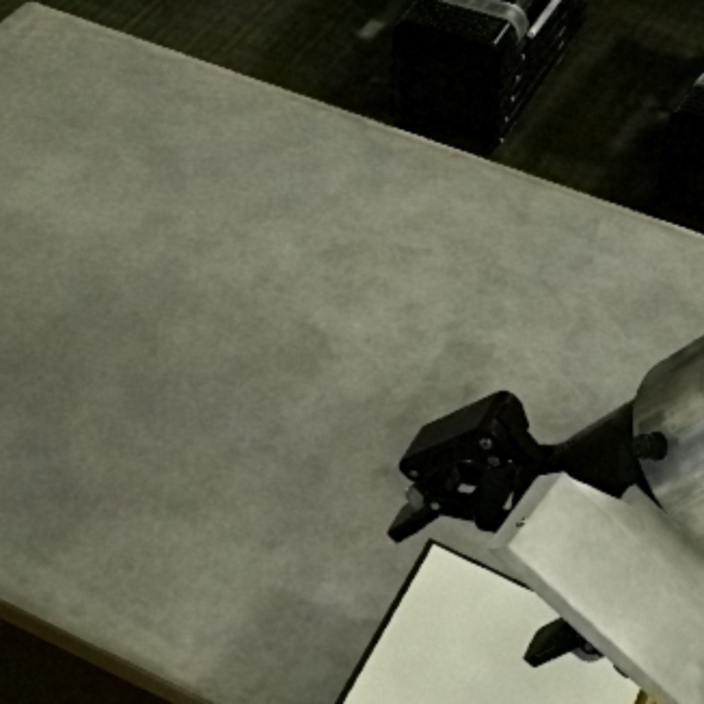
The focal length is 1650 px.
I'm trying to figure out if pixel (186,664) or the black rectangular block at (471,78) is closer to the camera. Which? Reply in plain English. -> Pixel (186,664), it seems.
Estimate the distance between the camera and pixel (439,692). Reply in plain English. -> Estimated at 90.3cm.
Estimate the distance between the camera and pixel (124,337). Reply in plain English. -> 120.4cm, roughly.
Give an estimate of the distance between the black rectangular block at (471,78) and pixel (124,337). Reply in plain English. -> ~91.9cm
Estimate the distance between the camera and pixel (260,340). Reply in plain English. -> Around 120.1cm.
Give the depth of pixel (186,523) relative to the camera. Reply in plain English. -> It's about 107.6cm away.
Depth of pixel (400,448) from the viewer? Reply in plain English. -> Its depth is about 112.3cm.
Work out how far pixel (560,407) is from pixel (400,448). Reply in plain English. -> It comes to 11.9cm.
